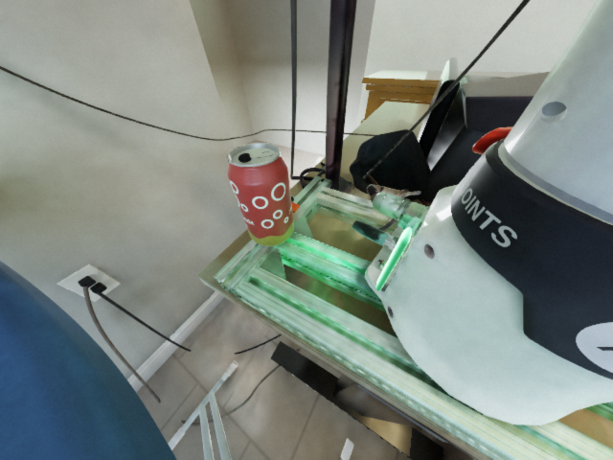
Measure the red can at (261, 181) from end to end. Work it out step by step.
Actual span ~ 12.4 cm
Edge pixels: (247, 144), (284, 242)
Apparent span = sqrt((284 - 247)**2 + (242 - 144)**2) = 105 px
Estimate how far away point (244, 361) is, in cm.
85.3
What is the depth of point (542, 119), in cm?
6.9
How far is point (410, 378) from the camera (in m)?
0.149
